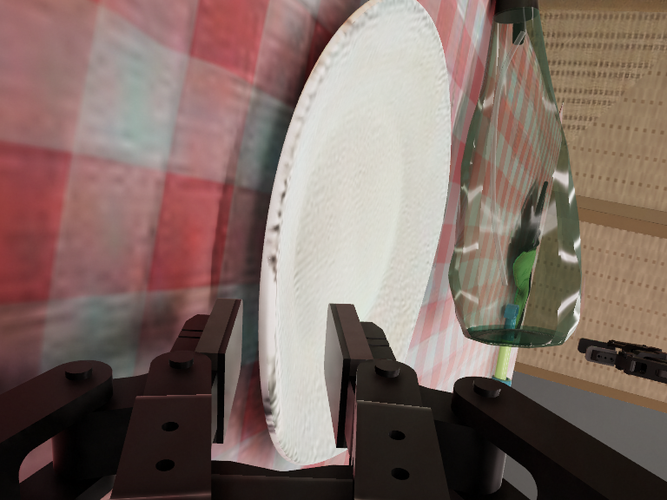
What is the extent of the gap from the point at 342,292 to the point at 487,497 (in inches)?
6.22

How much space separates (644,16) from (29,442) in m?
1.460

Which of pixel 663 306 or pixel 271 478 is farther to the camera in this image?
pixel 663 306

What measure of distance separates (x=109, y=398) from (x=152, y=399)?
0.071 feet

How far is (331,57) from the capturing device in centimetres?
18.0

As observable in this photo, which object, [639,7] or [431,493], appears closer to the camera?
[431,493]

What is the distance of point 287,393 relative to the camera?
206mm

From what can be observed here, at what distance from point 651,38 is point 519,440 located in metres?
1.415

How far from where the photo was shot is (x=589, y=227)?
1.451 metres

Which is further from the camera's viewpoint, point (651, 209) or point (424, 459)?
point (651, 209)

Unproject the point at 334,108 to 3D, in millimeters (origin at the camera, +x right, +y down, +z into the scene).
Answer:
(0, -53, 209)

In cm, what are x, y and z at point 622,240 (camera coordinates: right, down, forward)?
(70.1, -2.5, 142.7)

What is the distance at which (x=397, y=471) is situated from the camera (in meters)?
0.077

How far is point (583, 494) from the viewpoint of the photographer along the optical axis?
0.283ft

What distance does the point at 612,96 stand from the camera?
132.8cm

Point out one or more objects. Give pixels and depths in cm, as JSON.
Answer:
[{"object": "green spray bottle", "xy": [513, 170], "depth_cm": 39.7}]

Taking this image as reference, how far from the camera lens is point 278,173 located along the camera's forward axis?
16.7cm

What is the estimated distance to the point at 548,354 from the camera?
164.2cm
